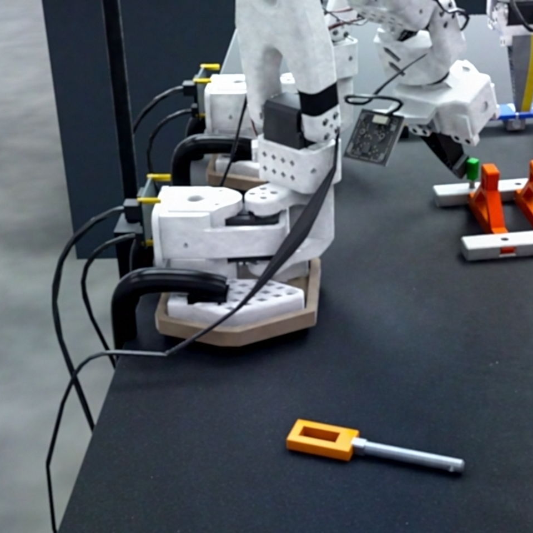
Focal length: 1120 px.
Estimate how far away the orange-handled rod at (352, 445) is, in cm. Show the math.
Real size ≈ 9.6 cm
Edge pixels: (290, 433), (464, 468)
Size in the image = √((464 - 290)² + (468 - 433)²) = 177 px
Distance from the camera = focal length × real size / size in the image = 1120 × 9.6 / 177 = 60.7 cm
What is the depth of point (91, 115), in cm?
232.6
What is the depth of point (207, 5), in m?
2.198
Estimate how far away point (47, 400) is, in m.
2.012
